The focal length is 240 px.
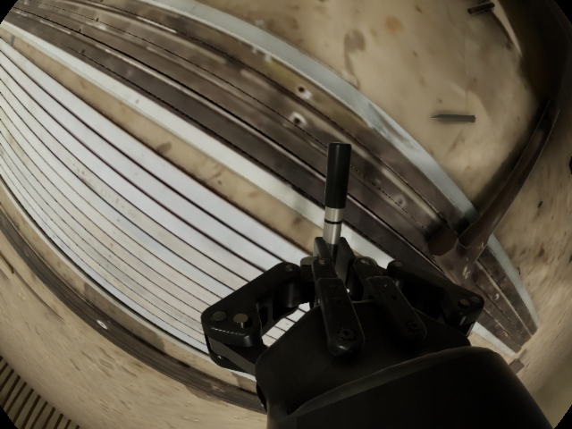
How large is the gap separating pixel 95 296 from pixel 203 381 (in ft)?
0.837

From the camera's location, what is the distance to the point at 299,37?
18.5 centimetres

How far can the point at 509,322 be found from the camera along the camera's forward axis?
0.309m

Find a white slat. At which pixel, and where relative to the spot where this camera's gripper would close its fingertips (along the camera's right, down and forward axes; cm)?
(252,225), offset (-6.5, -1.4, 7.1)

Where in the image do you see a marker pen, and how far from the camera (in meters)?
(333,238), 0.155 meters

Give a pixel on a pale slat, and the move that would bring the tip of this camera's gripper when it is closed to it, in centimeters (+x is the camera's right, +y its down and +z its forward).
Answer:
(132, 93), offset (-19.5, -15.5, 2.3)

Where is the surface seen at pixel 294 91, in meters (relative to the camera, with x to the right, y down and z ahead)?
(0.008, -0.112, 0.196)

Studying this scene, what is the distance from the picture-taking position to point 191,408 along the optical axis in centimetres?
44.7

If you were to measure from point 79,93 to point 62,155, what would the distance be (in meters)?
0.088

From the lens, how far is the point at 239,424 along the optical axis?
46.6cm

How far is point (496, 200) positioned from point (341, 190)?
23.4cm

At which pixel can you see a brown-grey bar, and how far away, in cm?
(152, 57), 18.0 cm

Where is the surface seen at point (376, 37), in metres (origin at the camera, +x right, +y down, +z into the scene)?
(0.092, -0.181, 0.181)

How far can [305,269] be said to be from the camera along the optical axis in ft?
0.416

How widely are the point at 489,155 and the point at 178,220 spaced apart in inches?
15.15

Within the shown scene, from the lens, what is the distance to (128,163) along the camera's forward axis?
0.219 meters

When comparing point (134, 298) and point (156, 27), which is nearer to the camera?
point (156, 27)

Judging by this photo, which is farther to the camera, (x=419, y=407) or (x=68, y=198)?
(x=68, y=198)

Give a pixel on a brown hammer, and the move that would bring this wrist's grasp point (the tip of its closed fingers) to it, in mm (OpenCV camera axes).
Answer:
(475,239), offset (187, 4, 41)

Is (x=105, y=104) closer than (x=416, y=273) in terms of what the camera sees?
No

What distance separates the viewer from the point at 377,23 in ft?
0.577

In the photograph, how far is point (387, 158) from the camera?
0.214 meters
